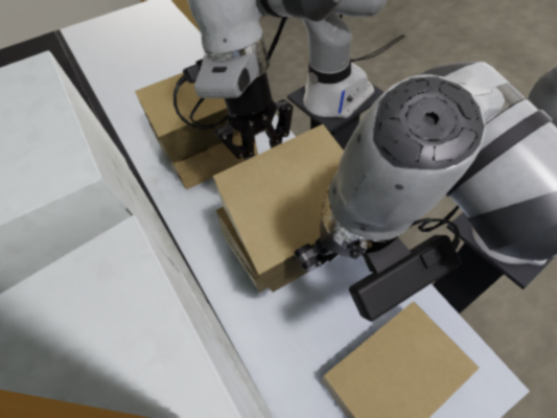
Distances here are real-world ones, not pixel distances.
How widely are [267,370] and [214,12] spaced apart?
0.62 m

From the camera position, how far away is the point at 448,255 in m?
0.38

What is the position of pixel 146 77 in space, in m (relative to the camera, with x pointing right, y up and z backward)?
(-0.451, 0.450, -1.261)

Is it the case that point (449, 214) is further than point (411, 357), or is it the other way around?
point (411, 357)

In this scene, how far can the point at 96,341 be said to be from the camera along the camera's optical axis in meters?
0.34

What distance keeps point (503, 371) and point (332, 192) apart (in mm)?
608

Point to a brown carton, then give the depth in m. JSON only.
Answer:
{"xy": [405, 386], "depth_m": 0.606}

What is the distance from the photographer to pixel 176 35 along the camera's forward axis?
55.11 inches

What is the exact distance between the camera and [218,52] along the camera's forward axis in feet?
1.61

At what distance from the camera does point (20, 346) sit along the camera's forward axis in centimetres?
34.6

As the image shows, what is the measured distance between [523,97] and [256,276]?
54.9 centimetres

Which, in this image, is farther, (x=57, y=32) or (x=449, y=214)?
(x=57, y=32)

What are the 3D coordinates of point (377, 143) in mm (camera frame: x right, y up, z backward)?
(66, 43, -239)

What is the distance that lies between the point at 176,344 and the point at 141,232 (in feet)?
0.45

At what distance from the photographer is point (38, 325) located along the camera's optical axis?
356mm

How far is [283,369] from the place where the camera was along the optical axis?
0.71 m

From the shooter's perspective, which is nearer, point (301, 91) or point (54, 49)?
point (301, 91)

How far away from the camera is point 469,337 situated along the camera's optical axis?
2.377 ft
